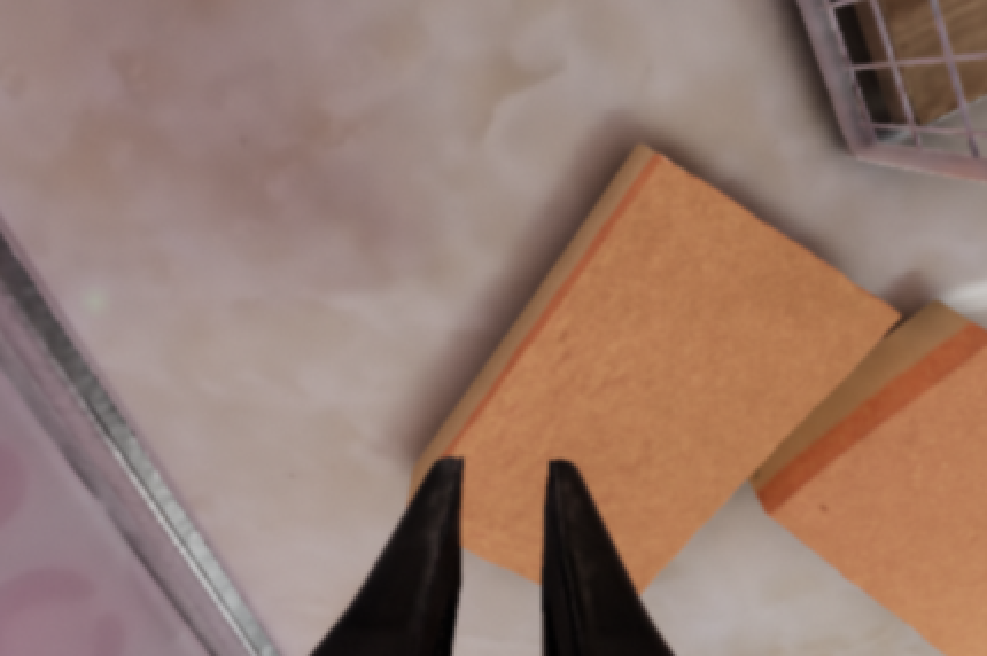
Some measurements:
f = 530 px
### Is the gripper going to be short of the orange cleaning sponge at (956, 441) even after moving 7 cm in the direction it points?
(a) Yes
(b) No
b

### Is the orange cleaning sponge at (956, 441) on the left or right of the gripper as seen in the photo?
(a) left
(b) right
b

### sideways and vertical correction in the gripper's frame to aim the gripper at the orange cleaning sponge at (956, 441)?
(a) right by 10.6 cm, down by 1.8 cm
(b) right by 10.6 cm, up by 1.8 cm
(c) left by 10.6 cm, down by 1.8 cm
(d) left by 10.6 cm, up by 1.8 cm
a

